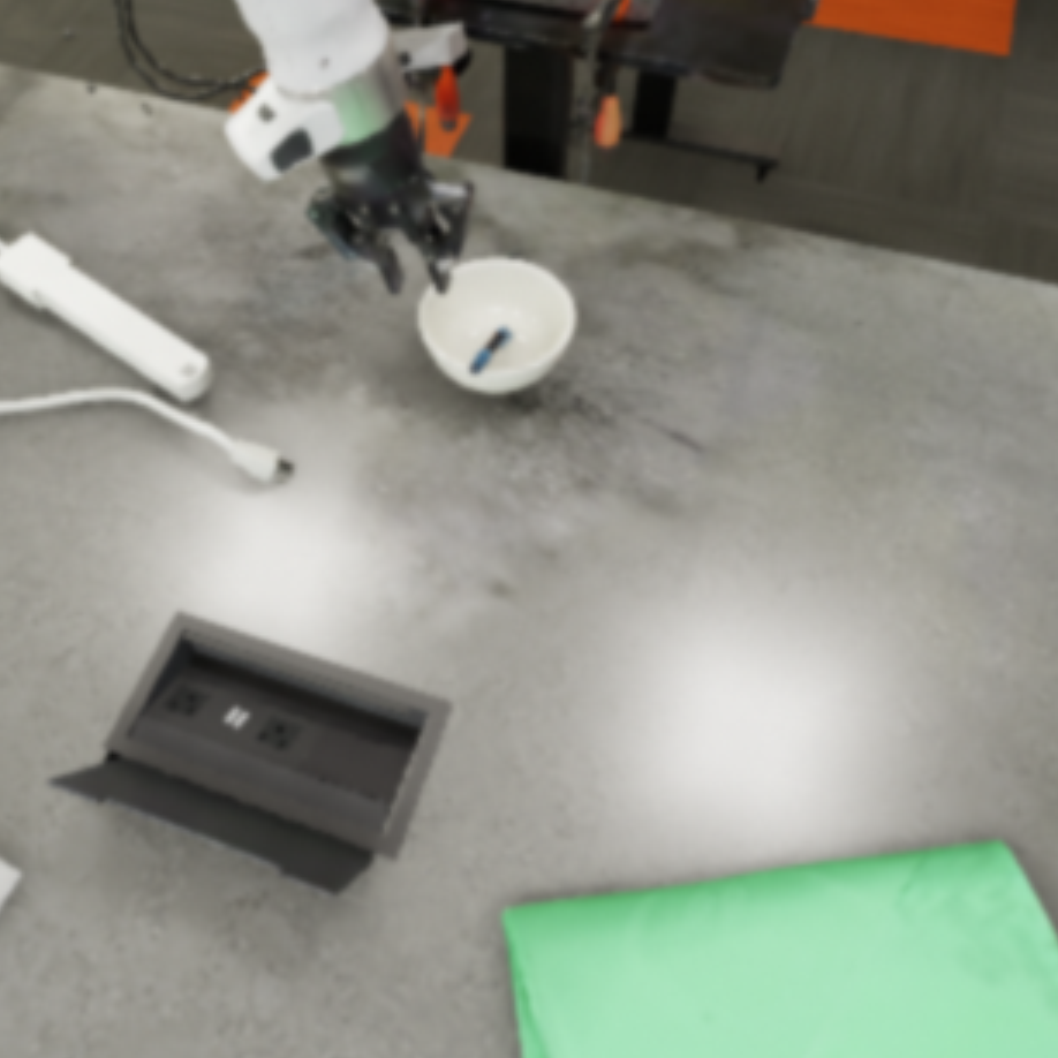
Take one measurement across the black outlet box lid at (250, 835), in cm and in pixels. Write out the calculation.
Actual size ~ 19.8 cm
Edges: (81, 771), (355, 875)
Apparent size = sqrt((355 - 81)**2 + (875 - 771)**2) = 293 px
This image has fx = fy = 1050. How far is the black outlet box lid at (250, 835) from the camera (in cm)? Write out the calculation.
Depth = focal length * actual size / apparent size = 1050 * 19.8 / 293 = 71.0 cm
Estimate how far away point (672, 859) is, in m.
0.689
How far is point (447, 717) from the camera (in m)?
0.752
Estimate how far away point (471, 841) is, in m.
0.703
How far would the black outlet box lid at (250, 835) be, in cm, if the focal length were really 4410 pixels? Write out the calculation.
Depth = focal length * actual size / apparent size = 4410 * 19.8 / 293 = 298.0 cm
